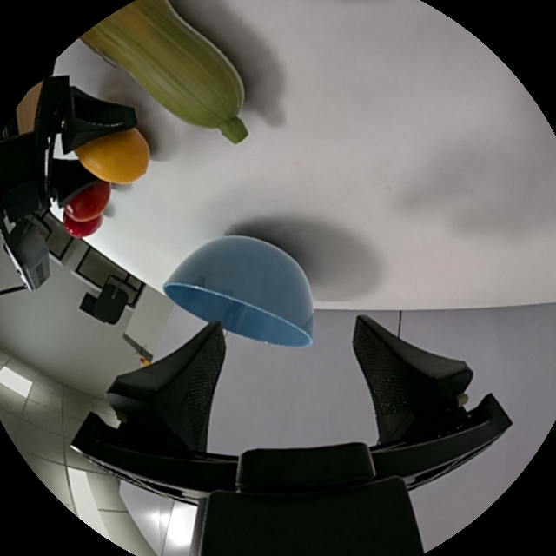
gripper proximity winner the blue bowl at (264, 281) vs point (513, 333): The blue bowl.
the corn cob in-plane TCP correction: 6 cm to the left; 14 cm up.
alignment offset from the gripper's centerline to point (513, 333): 36 cm to the right; 7 cm down.
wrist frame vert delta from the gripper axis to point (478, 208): 8 cm up.
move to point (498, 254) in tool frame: 23 cm to the right; 4 cm up; 5 cm forward.
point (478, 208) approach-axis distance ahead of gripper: 4 cm.
